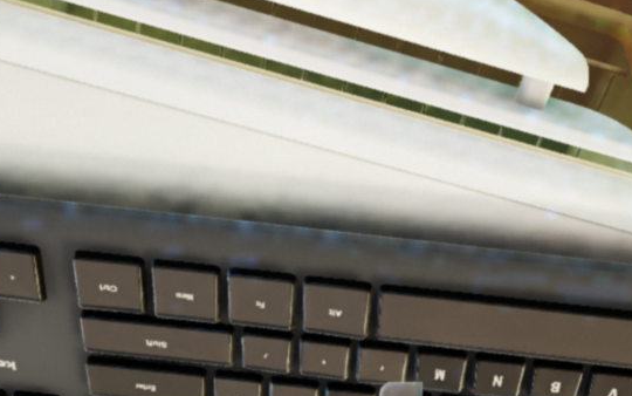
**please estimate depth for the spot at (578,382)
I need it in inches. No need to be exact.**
approximately 11 in

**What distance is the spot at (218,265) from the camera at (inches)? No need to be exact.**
approximately 11 in

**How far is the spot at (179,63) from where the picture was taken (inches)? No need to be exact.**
approximately 11 in

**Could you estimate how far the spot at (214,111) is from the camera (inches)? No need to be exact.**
approximately 11 in

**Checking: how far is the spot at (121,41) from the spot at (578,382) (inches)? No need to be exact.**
approximately 7 in

